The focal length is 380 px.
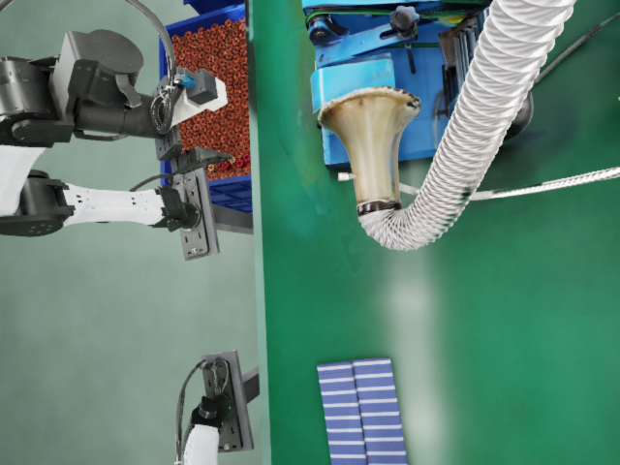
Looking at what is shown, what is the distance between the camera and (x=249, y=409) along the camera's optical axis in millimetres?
1698

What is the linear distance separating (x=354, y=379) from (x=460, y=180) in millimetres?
481

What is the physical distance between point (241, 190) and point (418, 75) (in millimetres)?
725

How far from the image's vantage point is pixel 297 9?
912mm

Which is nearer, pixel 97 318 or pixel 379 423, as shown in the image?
pixel 379 423

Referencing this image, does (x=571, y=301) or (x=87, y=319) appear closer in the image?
(x=571, y=301)

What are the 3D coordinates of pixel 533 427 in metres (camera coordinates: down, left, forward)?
(0.360, -0.412, 0.705)

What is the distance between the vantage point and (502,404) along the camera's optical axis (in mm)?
723

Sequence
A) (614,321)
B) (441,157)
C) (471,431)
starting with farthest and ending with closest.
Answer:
(471,431) > (614,321) > (441,157)

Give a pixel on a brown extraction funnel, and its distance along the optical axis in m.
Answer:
(361, 121), 0.633 m

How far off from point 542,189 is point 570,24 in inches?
15.51

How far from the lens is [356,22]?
73.7 cm

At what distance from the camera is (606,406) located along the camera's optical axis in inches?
26.47

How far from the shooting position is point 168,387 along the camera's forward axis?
72.25 inches

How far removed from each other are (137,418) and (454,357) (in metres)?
1.732

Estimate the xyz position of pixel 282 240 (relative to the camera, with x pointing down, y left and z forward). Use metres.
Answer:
(0.019, 0.064, 0.884)

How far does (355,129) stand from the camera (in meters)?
0.643

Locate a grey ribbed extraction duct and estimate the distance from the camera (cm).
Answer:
[471, 134], 47.0 cm

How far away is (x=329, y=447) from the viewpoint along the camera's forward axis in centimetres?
81.1
